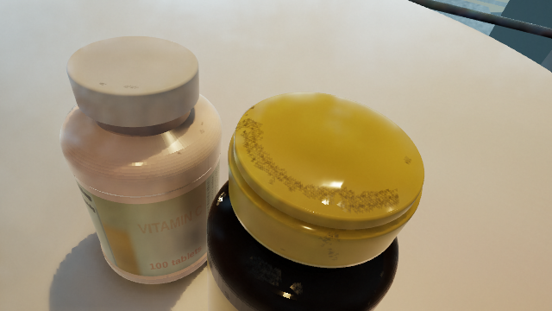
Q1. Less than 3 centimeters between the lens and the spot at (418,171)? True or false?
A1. False.

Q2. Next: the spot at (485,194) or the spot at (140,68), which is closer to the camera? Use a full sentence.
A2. Between the spot at (485,194) and the spot at (140,68), the one closer to the camera is the spot at (140,68).

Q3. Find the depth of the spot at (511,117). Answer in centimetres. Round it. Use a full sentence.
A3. The photo places the spot at (511,117) at a depth of 31 centimeters.

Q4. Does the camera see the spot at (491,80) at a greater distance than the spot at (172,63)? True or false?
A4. True.

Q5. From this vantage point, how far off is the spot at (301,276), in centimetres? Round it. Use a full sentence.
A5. Measured from the camera, the spot at (301,276) is 7 centimeters away.

